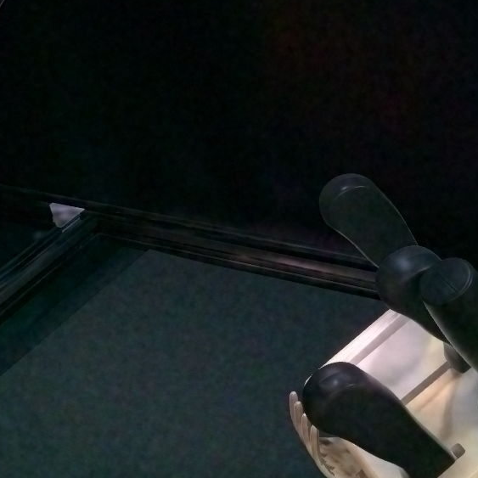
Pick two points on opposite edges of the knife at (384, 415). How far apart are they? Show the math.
Physical size ≈ 1.6 cm
Endpoints: (363, 449), (397, 397)
Size in the image = √((397 − 363)² + (449 − 397)²) = 62 px
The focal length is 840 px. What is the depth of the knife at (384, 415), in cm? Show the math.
Distance from the camera = focal length × physical size ÷ size in the image = 840 × 1.6 ÷ 62 = 21.7 cm
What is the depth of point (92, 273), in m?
0.552
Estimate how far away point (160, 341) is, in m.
0.480
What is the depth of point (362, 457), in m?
0.250
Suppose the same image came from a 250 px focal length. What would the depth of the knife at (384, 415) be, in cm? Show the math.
Distance from the camera = focal length × physical size ÷ size in the image = 250 × 1.6 ÷ 62 = 6.5 cm
